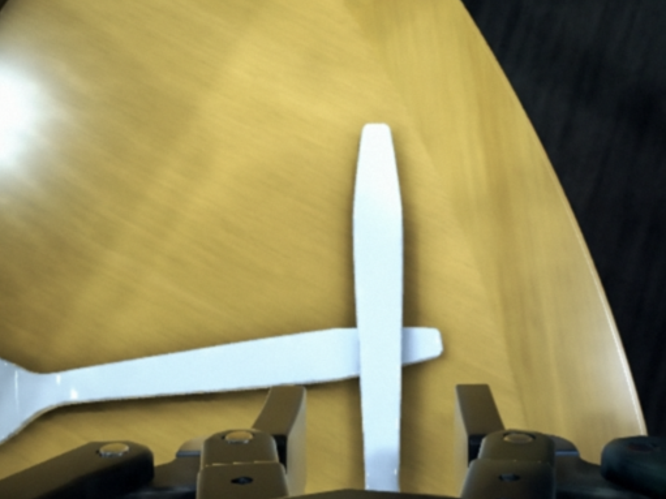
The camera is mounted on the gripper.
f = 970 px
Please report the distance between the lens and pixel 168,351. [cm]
26.0 cm
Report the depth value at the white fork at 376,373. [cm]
24.6 cm
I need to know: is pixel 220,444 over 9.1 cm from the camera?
yes
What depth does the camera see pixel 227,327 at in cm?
26.1 cm
